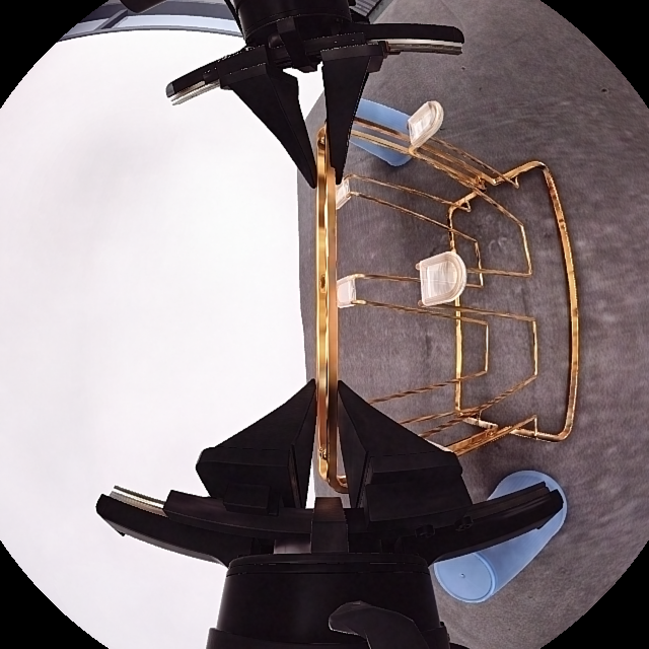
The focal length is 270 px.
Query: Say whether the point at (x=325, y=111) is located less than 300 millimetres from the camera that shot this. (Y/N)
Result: N
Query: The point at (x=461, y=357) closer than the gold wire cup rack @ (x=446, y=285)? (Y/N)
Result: N
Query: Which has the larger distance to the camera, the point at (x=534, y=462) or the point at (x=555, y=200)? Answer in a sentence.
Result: The point at (x=534, y=462) is more distant.
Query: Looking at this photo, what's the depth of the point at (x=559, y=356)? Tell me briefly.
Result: 157 millimetres, roughly.
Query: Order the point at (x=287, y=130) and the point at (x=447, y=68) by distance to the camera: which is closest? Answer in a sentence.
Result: The point at (x=287, y=130) is the nearer one.
